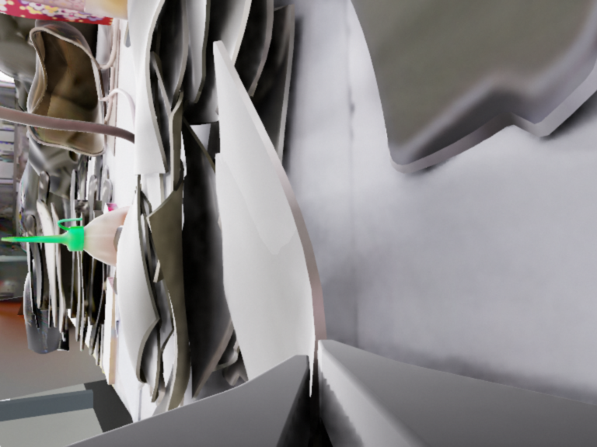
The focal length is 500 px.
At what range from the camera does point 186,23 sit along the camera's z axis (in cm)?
28.5

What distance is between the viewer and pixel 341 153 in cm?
22.1

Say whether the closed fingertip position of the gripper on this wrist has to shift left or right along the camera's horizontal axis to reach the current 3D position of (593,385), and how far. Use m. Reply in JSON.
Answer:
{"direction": "right", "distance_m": 0.068}

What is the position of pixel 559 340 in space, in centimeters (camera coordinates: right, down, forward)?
(6.7, 3.0, 12.8)

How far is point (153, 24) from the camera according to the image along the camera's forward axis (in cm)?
27.1

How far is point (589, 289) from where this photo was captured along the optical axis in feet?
0.396

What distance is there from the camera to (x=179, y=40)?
0.291m

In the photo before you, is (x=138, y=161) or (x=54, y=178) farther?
(x=54, y=178)

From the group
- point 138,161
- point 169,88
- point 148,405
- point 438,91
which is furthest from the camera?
point 148,405

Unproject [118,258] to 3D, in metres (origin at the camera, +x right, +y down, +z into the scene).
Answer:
(-0.147, 0.029, 0.413)

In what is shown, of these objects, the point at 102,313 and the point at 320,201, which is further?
the point at 102,313

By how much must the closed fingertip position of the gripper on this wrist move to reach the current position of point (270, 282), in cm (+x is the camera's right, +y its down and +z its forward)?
(-1.0, -1.1, 5.1)

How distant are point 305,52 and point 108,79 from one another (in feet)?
2.757

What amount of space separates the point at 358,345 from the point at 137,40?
0.269 meters

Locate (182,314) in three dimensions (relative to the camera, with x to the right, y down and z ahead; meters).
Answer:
(-0.061, 0.048, 0.265)

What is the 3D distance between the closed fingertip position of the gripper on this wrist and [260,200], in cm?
5.8

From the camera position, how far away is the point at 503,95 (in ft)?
0.460

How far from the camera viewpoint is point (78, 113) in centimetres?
112.6

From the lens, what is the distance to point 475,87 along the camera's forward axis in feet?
0.489

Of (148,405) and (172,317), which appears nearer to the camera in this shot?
(172,317)

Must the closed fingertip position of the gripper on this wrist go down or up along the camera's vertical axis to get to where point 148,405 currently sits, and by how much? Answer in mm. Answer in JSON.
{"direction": "down", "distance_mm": 186}

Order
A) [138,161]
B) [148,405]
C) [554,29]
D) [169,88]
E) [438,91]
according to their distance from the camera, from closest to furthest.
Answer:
[554,29]
[438,91]
[169,88]
[138,161]
[148,405]

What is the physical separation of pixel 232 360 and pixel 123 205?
0.571 m

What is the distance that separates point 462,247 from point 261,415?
0.131 meters

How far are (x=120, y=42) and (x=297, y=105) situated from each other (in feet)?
2.265

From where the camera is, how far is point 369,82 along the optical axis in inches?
8.01

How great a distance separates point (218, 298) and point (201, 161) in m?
0.080
